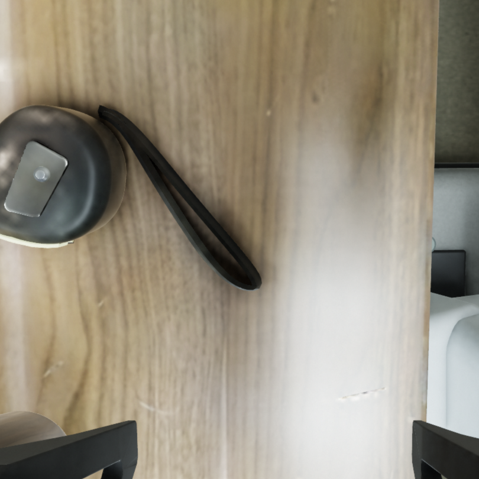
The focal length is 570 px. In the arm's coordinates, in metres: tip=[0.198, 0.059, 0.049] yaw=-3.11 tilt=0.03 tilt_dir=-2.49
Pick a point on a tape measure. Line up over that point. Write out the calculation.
Tape measure: at (7, 183)
Going straight down, the gripper lands at: (284, 325)
Error right in the image ~ -0.123 m
Error up in the image ~ 0.079 m
Image right, in the arm's axes = (cos(yaw), sin(yaw)) = (cos(-3.11), sin(-3.11)) = (-1.000, -0.032)
Image up, in the arm's axes = (-sin(yaw), cos(yaw)) = (0.032, -1.000)
Move = error right * image right + error up * image up = -0.123 * (-1.000, -0.032) + 0.079 * (0.032, -1.000) = (0.126, -0.075) m
Target = tip + move = (0.198, 0.059) + (0.126, -0.075) = (0.324, -0.016) m
Length of the move = sqrt(0.126**2 + (-0.075)**2) = 0.147 m
Already lined up (within 0.02 m)? 0.147 >= 0.02, so no
